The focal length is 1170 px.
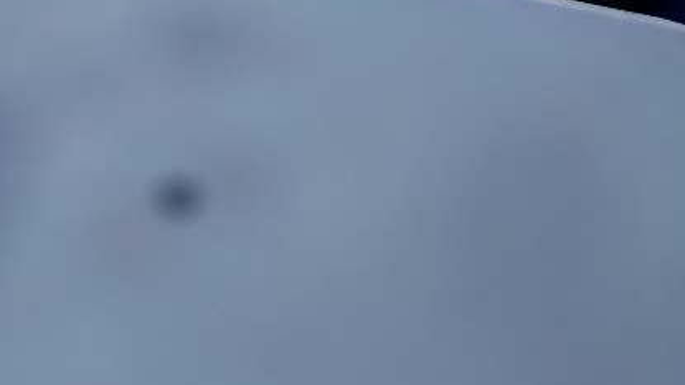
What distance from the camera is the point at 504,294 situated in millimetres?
102

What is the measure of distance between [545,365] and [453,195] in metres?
0.018

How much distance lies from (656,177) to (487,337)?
0.079 feet

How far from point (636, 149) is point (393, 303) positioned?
0.029 m

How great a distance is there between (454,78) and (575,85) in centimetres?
1.2

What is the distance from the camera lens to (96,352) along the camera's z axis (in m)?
0.096

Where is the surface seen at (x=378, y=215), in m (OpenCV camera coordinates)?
(0.003, 0.002, 0.105)

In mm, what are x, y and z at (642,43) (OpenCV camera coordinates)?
(30, -15, 118)

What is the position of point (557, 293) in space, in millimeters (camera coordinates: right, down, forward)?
(19, 9, 103)

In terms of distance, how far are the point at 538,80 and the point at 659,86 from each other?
0.040 ft

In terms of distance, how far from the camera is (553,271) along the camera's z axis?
0.341ft

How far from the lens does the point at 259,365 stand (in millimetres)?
97

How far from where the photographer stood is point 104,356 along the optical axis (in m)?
0.096

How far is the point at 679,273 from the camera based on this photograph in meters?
0.105

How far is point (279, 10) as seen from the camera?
116mm

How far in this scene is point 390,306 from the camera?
0.330ft

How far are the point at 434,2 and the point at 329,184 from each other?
0.081 ft

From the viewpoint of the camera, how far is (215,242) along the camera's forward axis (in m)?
0.102
